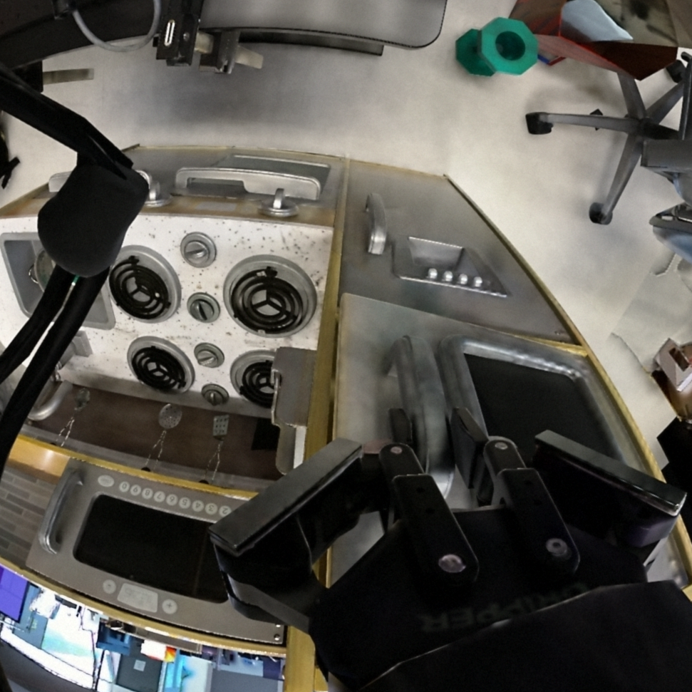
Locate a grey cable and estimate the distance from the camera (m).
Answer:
[154, 31], 0.155 m

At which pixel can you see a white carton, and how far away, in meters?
(676, 358), 1.160 meters

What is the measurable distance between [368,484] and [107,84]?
47.34 inches

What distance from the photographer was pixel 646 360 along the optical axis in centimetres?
130.8

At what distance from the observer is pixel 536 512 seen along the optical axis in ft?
0.250

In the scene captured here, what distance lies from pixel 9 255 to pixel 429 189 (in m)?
0.852

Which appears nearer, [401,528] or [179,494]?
[401,528]

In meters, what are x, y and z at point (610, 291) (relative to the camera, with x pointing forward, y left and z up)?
(1.096, -0.979, 0.204)

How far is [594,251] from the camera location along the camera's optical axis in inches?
39.58

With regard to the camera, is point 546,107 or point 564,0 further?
point 546,107

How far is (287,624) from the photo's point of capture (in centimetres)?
7.4

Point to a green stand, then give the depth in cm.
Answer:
[499, 40], 54.2 cm

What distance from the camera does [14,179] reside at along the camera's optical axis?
2.733ft

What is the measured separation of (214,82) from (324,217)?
2.134ft

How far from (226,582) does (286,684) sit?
8.0cm

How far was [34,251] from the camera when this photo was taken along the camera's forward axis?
51.0cm

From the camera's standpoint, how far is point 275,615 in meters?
0.070

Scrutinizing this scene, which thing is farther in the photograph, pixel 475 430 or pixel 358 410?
pixel 358 410

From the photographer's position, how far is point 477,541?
77 mm

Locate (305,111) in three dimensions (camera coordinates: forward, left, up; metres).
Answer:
(0.799, 0.107, 0.600)
